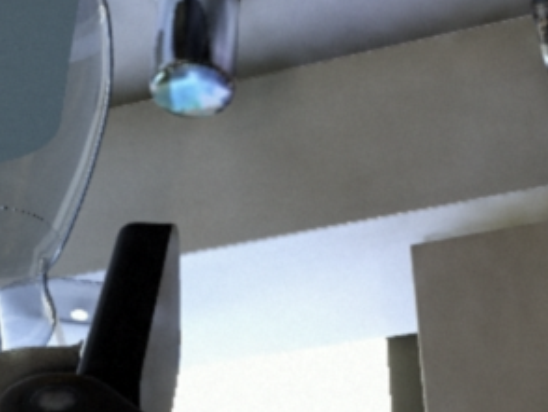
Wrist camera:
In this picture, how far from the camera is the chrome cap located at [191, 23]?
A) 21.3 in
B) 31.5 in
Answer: A
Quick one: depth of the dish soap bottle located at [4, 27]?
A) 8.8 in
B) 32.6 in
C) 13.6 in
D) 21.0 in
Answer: D
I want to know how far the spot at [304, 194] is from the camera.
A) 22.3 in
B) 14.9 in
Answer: A
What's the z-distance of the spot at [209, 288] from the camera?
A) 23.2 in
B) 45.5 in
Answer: A
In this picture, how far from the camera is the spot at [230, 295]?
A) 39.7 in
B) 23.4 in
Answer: B
